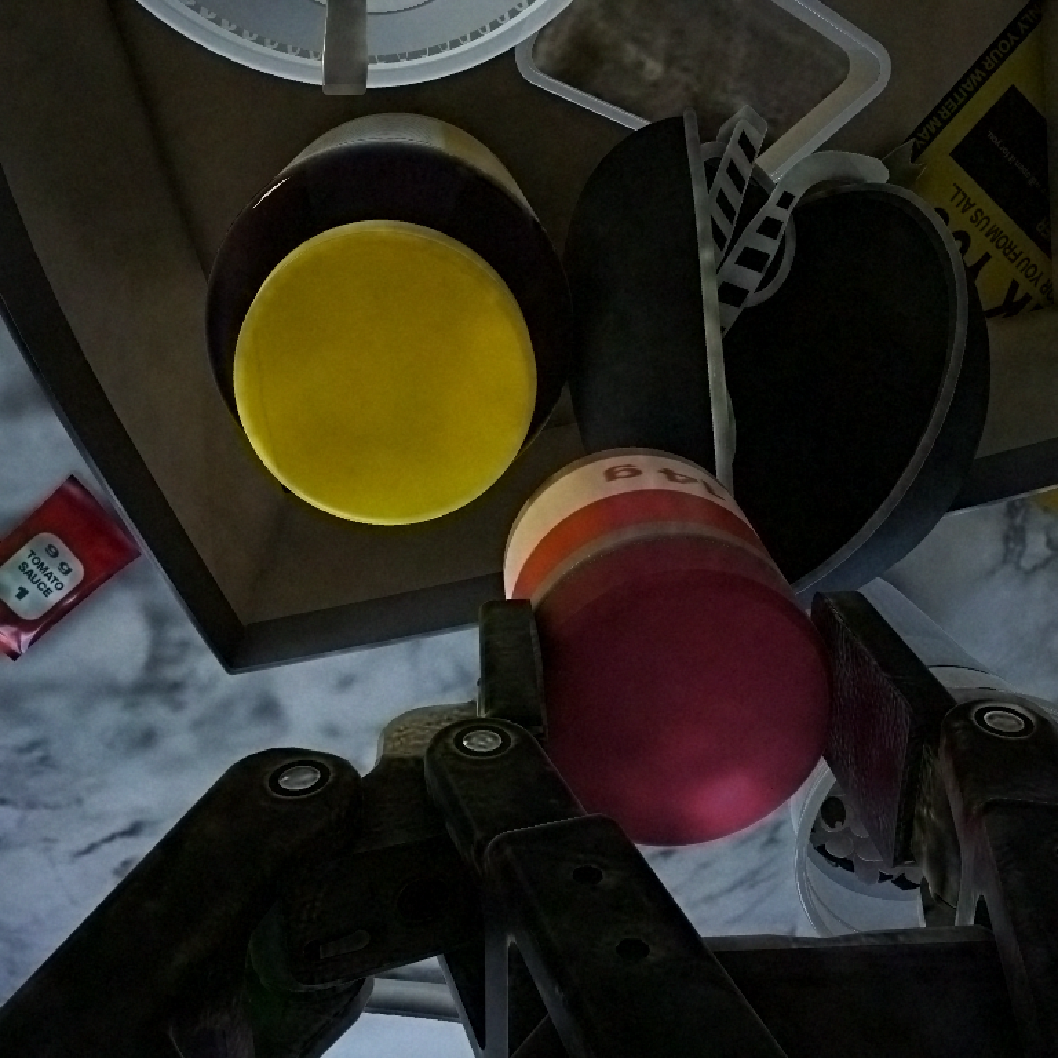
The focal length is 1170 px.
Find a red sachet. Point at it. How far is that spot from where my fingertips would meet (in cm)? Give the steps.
Where the fingertips would meet: at (664, 650), depth ≈ 17.0 cm
Red sachet: at (53, 562), depth ≈ 38.5 cm
Forward = object depth - fingertip depth = 38.5 - 17.0 = 21.5 cm
Right of the fingertips ≈ -17.7 cm
Down from the fingertips ≈ -0.7 cm
Straight-line distance = sqrt(forward^2 + right^2 + down^2) = sqrt(21.5^2 + (-17.7)^2 + (-0.7)^2) = 27.9 cm
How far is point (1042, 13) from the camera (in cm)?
34.8
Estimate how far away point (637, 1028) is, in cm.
7.6
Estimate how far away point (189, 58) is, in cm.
33.4
